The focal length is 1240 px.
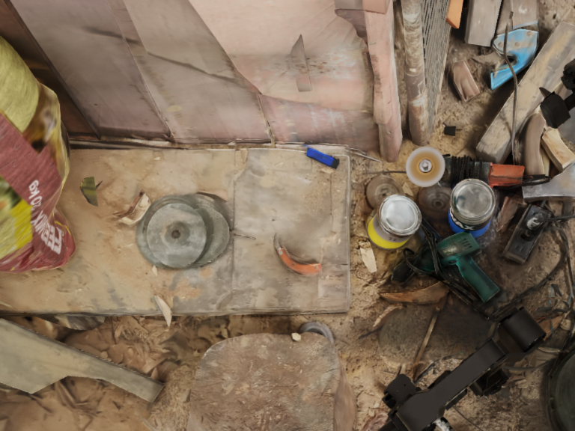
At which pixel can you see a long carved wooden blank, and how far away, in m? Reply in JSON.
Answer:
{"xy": [42, 355], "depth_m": 2.613}

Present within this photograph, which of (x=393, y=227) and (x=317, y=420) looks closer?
(x=317, y=420)

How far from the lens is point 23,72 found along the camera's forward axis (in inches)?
91.38

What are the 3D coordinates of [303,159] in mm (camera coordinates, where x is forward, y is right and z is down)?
(2712, 35, -124)

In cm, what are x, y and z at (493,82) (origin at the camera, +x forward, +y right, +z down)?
(279.7, 46.4, -30.0)

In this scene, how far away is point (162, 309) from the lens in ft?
8.625

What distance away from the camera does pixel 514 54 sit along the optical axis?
2798mm

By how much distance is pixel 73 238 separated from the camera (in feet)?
8.819

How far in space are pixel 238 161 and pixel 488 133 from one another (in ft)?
1.816

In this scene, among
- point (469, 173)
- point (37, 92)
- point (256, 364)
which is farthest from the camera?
point (469, 173)

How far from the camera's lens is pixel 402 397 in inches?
95.57

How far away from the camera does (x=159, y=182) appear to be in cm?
271.8

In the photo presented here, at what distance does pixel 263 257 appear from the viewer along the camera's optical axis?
265.7 cm

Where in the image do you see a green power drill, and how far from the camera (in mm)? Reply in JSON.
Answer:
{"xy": [462, 256], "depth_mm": 2649}

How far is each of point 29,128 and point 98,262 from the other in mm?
432

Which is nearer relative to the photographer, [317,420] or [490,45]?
[317,420]

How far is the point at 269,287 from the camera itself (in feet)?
8.654

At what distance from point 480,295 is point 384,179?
1.105 ft

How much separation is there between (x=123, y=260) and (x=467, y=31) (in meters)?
0.912
